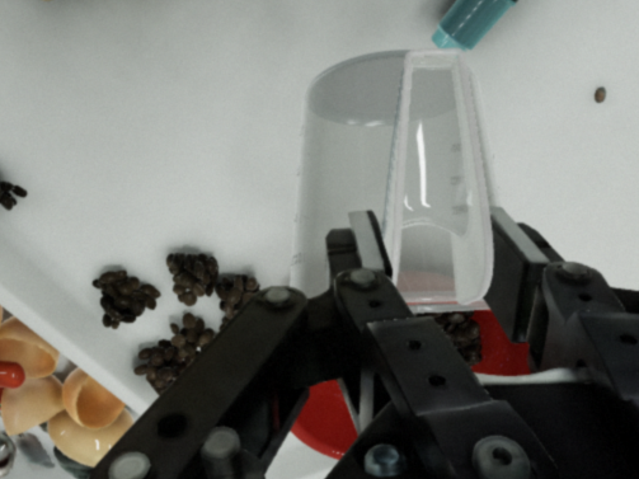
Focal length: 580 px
depth from camera for pixel x=576, y=189 33.3 centimeters.
Using depth, how far is the red handled knife seen at x=12, y=371 from pixel x=135, y=339? 7.8 centimeters.
How far is the red handled knife seen at x=12, y=371 from me, looking through this camera? 33.9 centimeters.
For this photo, is pixel x=53, y=376 or pixel x=172, y=442 closer to the camera? Pixel x=172, y=442.
is pixel x=135, y=339 more distant from the lens than pixel x=551, y=361 Yep.
Less than 40 centimeters between the lens and pixel x=299, y=123? Yep.
